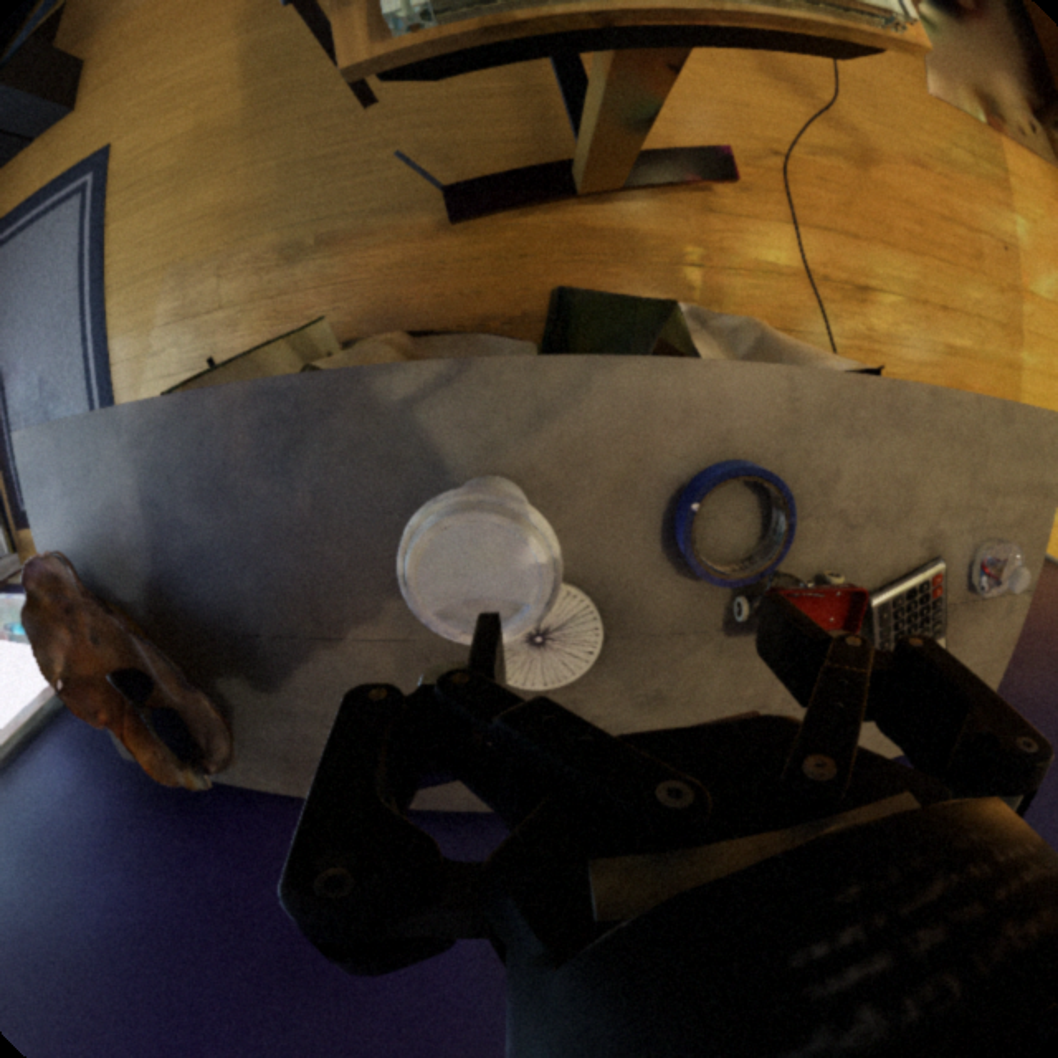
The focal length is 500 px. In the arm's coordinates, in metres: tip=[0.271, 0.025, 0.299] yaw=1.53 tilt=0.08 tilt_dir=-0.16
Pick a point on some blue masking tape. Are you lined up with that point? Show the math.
Blue masking tape: pixel (705, 571)
Where the gripper would land: (574, 478)
Error right in the picture ≈ 0.095 m
Error up in the picture ≈ -0.068 m
Picture right, in the arm's axes = (cos(yaw), sin(yaw)) = (cos(1.53), sin(1.53)) = (0.041, 0.999)
Picture up, in the arm's axes = (-sin(yaw), cos(yaw)) = (-0.999, 0.041)
Move = error right × picture right + error up × picture up = 0.095 × (0.041, 0.999) + (-0.068) × (-0.999, 0.041) = (0.072, 0.092) m
New position = tip + move = (0.271, 0.025) + (0.072, 0.092) = (0.343, 0.117) m
Length of the move = √(0.072² + 0.092²) = 0.117 m
Lined up (within 0.02 m)? 0.117 ≥ 0.02, so no
